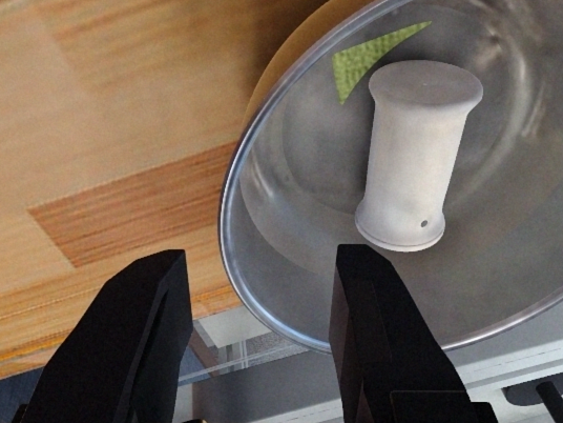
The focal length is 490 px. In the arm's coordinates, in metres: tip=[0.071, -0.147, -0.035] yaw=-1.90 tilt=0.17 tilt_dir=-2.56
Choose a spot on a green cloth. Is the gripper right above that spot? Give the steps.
Green cloth: at (351, 63)
Going straight down, the gripper lands at: (240, 178)
Offset right in the picture ≈ 0.036 m
Offset up in the picture ≈ 0.025 m
Picture right, in the arm's axes = (cos(yaw), sin(yaw)) = (cos(-1.90), sin(-1.90)) = (-0.323, -0.946)
Picture up, in the arm's axes = (-sin(yaw), cos(yaw)) = (0.946, -0.323)
Move = offset right · picture right + offset up · picture up = 0.036 · (-0.323, -0.946) + 0.025 · (0.946, -0.323) = (0.012, -0.042) m
Target = tip + move = (0.071, -0.147) + (0.012, -0.042) = (0.083, -0.189) m
Distance to move = √(0.012² + (-0.042)²) = 0.044 m
Lined up (within 0.02 m)? 0.044 ≥ 0.02, so no
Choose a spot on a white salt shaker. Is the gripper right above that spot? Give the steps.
White salt shaker: at (412, 160)
Going straight down, the gripper lands at: (240, 178)
Offset right in the picture ≈ 0.048 m
Offset up in the picture ≈ 0.008 m
Picture right, in the arm's axes = (cos(yaw), sin(yaw)) = (cos(-1.90), sin(-1.90)) = (-0.323, -0.946)
Picture up, in the arm's axes = (-sin(yaw), cos(yaw)) = (0.946, -0.323)
Move = offset right · picture right + offset up · picture up = 0.048 · (-0.323, -0.946) + 0.008 · (0.946, -0.323) = (-0.008, -0.048) m
Target = tip + move = (0.071, -0.147) + (-0.008, -0.048) = (0.063, -0.195) m
Distance to move = √((-0.008)² + (-0.048)²) = 0.049 m
Lined up (within 0.02 m)? 0.049 ≥ 0.02, so no
